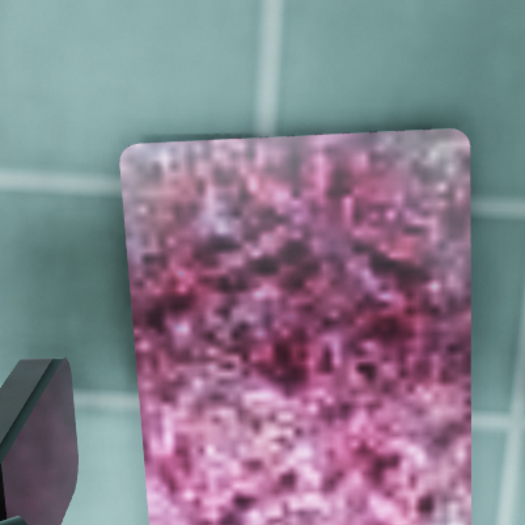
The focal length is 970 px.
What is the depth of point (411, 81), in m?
0.16
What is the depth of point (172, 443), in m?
0.17
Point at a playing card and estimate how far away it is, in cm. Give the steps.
Pixel: (261, 440)
Endpoints: (135, 353), (471, 349)
Apparent span = √((471 − 135)² + (353 − 349)²) = 336 px
True span ≈ 5.7 cm
Distance from the camera = focal length × true span ÷ apparent span = 970 × 5.7 ÷ 336 = 16.5 cm
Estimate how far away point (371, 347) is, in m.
0.17
